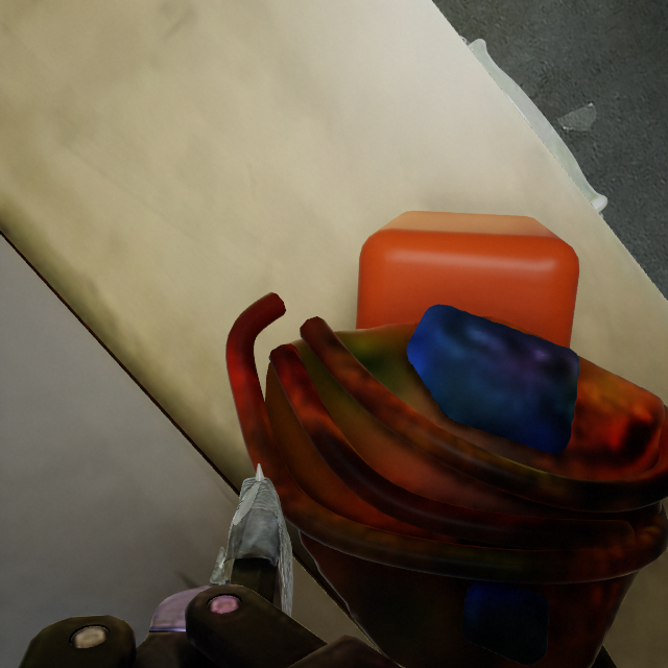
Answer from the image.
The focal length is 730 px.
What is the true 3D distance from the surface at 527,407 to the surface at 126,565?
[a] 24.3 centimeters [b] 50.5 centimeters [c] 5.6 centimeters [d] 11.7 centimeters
d
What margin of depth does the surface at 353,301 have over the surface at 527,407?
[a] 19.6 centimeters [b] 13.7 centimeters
b
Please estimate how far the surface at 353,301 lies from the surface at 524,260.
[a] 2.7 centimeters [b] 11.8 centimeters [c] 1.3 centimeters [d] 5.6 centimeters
b
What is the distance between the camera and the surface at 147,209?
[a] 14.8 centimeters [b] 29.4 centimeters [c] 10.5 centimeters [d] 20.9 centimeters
b
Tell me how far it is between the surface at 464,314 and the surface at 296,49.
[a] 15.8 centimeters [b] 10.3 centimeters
a
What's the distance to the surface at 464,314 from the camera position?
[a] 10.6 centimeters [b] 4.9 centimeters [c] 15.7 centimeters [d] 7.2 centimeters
c
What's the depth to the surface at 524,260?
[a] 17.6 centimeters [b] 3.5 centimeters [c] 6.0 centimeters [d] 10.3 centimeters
a
